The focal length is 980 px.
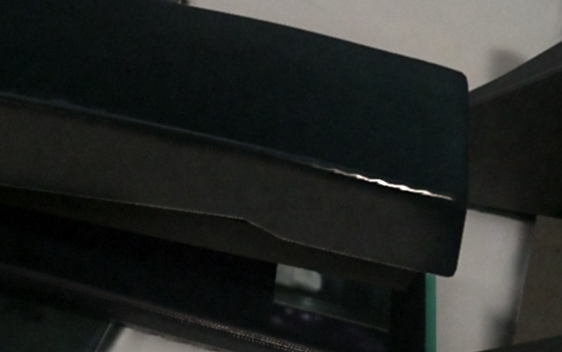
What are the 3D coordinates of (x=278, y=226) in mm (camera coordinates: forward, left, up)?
(171, 0, -9)

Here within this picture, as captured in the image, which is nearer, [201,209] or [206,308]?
[201,209]

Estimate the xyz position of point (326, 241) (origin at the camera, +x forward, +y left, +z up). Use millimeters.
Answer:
(172, -8, -11)

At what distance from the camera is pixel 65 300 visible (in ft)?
0.634

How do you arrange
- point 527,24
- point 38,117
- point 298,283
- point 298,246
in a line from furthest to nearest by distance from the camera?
1. point 527,24
2. point 298,283
3. point 298,246
4. point 38,117

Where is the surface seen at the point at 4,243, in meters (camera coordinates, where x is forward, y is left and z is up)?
(0.193, 0.055, -0.013)

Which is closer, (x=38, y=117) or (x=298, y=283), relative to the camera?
(x=38, y=117)

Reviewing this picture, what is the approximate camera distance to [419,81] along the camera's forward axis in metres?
0.179

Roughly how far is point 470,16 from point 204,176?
0.554ft

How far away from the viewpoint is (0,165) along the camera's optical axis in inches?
6.66

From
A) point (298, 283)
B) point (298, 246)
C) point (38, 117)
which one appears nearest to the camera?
point (38, 117)

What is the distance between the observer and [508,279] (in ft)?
0.782

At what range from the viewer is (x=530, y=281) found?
1.281 m

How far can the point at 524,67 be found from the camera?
0.732 ft

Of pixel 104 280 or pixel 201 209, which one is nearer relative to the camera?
pixel 201 209

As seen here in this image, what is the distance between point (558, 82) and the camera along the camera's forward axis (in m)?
0.218

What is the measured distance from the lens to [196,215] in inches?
7.02

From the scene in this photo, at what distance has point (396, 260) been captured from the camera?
0.569 feet

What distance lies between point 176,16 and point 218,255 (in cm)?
5.5

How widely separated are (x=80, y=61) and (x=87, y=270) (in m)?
0.048

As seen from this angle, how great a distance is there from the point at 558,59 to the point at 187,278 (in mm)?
95

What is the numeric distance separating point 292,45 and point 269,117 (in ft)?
0.063
